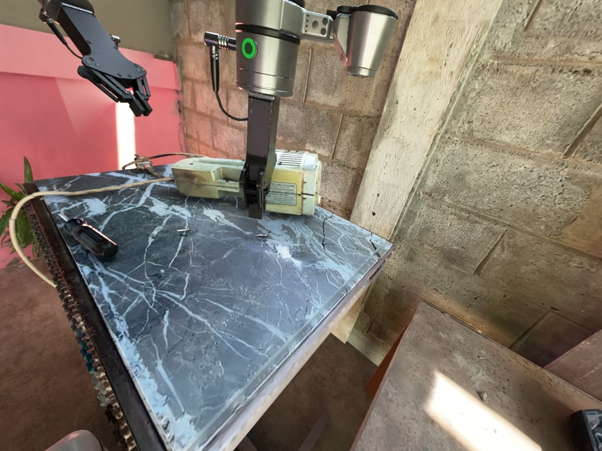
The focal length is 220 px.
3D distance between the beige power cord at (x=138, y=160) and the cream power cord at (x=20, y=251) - 225 mm
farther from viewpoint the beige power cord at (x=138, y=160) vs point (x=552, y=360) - point (x=552, y=360)
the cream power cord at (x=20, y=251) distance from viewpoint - 337 mm
